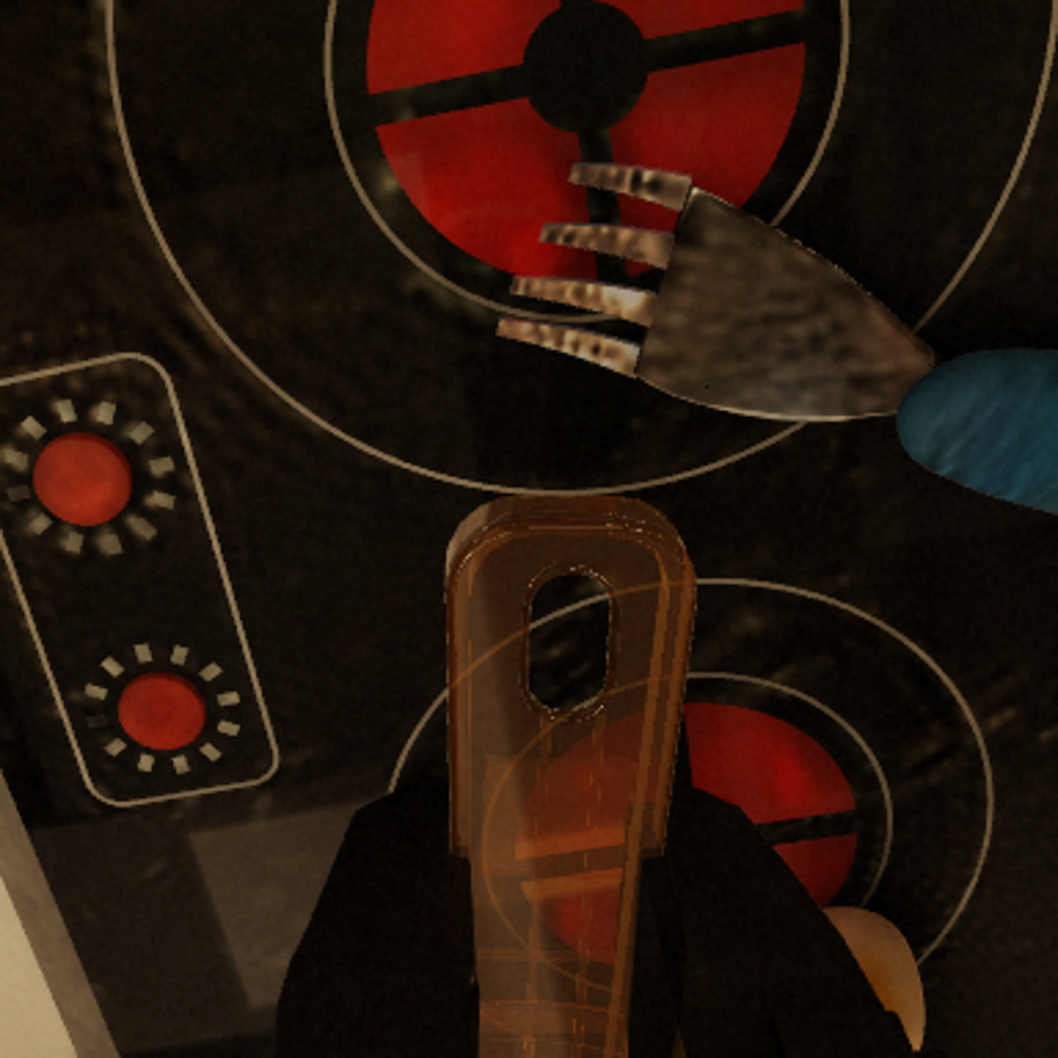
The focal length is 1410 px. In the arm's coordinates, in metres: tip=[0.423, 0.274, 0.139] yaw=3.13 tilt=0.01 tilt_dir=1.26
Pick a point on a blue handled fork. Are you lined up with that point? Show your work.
Blue handled fork: pixel (723, 315)
Where the gripper would land: (511, 631)
Error right in the image ≈ 0.023 m
Error up in the image ≈ 0.047 m
Image right, in the arm's axes = (cos(yaw), sin(yaw)) = (cos(3.13), sin(3.13)) = (-1.000, 0.012)
Image up, in the arm's axes = (-sin(yaw), cos(yaw)) = (-0.012, -1.000)
Move = error right × image right + error up × image up = 0.023 × (-1.000, 0.012) + 0.047 × (-0.012, -1.000) = (-0.024, -0.047) m
Goal = tip + move = (0.423, 0.274) + (-0.024, -0.047) = (0.399, 0.227) m
Distance to move = √((-0.024)² + (-0.047)²) = 0.053 m
Lined up (within 0.02 m)? 0.053 ≥ 0.02, so no
